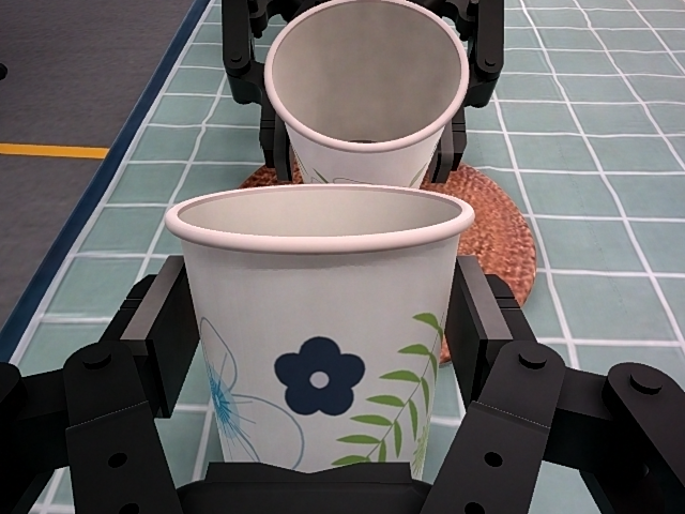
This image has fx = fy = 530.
delta depth the spot at pixel (477, 86) vs the white paper cup at (313, 283)? Use cm.
13.9

Depth reading at the spot at pixel (163, 213)? Use cm.
27.6

what depth is the spot at pixel (35, 410) at
Use cm.
9.6

Does the spot at pixel (463, 371) fall at a range of less than 6.8 cm from the camera?
no

More than 4.2 cm between the camera and the spot at pixel (642, 429)?
yes

